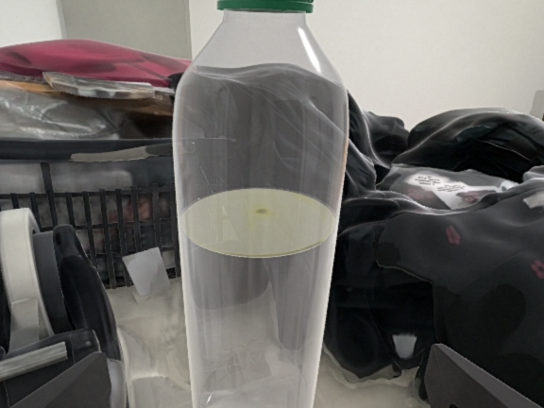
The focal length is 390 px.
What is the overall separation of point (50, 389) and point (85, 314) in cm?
19.8

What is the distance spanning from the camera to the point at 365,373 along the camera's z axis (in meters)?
0.306

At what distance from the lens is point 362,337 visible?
1.028 ft

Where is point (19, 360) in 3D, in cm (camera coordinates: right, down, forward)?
(-11.3, 7.0, 18.0)

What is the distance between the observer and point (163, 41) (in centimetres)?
157.6

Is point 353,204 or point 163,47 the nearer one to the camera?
point 353,204

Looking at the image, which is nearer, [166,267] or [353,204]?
[353,204]

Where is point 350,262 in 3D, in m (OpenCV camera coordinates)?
(0.063, 0.046, 0.313)

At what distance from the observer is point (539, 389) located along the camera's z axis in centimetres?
23.3

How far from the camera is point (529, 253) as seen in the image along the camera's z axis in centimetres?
27.6

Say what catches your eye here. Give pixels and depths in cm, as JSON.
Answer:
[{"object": "maroon cloth", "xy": [26, 62], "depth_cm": 38.7}, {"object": "dark grey plastic basket", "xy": [151, 281], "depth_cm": 36.8}, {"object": "black garment", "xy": [413, 249], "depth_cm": 30.2}, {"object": "clear bottle", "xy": [246, 179], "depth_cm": 16.4}]

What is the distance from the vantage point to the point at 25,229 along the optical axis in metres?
0.252

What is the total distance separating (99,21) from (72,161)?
1.372 m

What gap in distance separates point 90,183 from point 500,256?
35.2cm

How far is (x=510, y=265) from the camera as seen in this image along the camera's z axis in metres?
0.273

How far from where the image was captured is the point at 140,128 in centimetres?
37.0

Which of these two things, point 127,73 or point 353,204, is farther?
point 127,73

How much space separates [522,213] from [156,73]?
38.1cm
